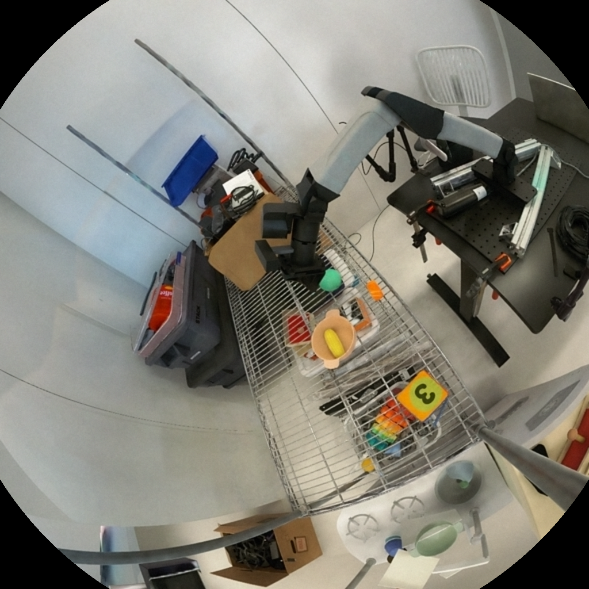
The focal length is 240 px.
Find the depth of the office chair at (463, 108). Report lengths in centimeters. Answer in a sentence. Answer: The camera is separated from the office chair at (463, 108) by 95.3 cm.
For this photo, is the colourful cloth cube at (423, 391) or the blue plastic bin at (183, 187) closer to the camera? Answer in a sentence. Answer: Comparing how far the colourful cloth cube at (423, 391) and the blue plastic bin at (183, 187) are from the camera, the nearer is the colourful cloth cube.
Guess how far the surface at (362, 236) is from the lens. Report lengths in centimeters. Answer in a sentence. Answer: The distance from the camera to the surface at (362, 236) is 169.1 cm.
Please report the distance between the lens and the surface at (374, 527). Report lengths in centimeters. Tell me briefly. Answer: The scene depth at the surface at (374, 527) is 50.1 cm.
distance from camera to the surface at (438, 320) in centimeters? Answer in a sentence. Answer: The surface at (438, 320) lies at roughly 113.1 cm from the camera.
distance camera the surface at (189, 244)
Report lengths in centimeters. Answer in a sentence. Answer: The z-distance from the camera to the surface at (189, 244) is 130.5 cm.
